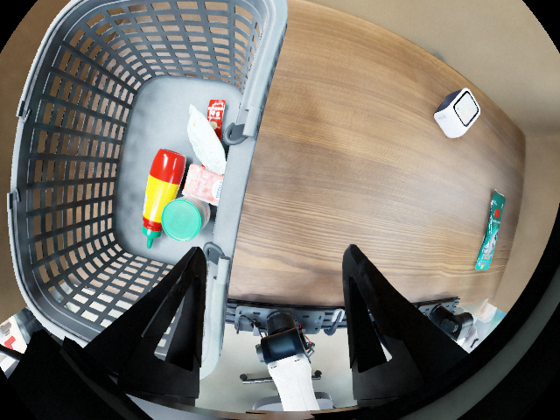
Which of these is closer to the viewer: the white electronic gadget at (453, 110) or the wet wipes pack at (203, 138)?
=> the wet wipes pack
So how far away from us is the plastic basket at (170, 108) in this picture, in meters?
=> ~0.357 meters
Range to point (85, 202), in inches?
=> ~10.4 inches
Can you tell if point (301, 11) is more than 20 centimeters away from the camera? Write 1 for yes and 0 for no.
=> 1
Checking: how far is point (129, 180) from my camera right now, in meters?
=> ~0.367 meters
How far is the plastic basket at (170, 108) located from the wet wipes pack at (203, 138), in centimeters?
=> ~12.9 centimeters
